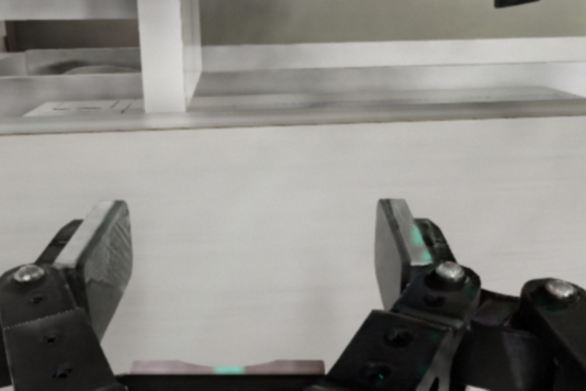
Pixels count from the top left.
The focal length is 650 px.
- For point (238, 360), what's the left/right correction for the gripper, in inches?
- 0.4 inches left
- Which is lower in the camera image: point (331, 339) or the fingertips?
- point (331, 339)
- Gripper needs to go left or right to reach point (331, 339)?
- right
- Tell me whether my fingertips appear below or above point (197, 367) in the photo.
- above
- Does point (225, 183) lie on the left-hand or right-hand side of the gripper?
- left
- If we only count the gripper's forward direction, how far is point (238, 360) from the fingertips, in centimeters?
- 5.9 centimeters
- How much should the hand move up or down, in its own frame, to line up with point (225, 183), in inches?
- 0.6 inches down
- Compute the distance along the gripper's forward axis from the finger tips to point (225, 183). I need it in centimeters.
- 6.7 centimeters
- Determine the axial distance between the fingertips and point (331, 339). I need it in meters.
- 0.063 meters
